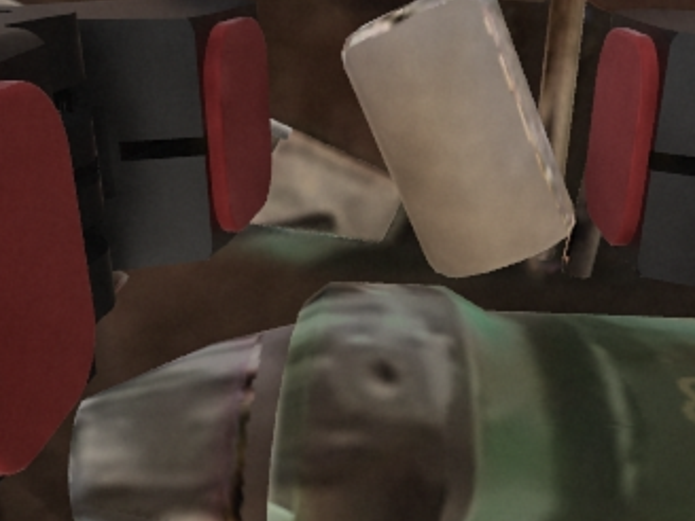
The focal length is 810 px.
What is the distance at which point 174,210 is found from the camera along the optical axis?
13.2cm

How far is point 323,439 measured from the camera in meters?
0.128

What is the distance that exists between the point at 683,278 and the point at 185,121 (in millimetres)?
82

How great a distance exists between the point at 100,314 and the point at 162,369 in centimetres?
4.4

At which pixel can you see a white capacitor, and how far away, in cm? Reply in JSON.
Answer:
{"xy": [412, 92], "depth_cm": 15.0}

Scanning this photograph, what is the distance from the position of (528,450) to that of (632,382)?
2.3cm

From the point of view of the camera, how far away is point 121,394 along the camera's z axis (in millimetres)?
158

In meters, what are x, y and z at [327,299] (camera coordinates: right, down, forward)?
(-0.004, 0.007, 0.146)

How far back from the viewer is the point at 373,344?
0.447ft

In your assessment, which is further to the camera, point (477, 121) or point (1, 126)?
point (477, 121)

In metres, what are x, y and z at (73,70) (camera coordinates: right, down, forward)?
(-0.035, -0.024, 0.109)

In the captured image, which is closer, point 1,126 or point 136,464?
point 1,126

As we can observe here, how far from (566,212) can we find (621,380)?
0.037 metres

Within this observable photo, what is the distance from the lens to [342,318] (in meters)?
0.141

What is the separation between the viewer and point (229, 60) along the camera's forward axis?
0.133 metres

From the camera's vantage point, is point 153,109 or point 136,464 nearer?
point 153,109

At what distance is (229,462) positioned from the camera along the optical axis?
0.141 metres

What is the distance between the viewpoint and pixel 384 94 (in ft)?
0.503
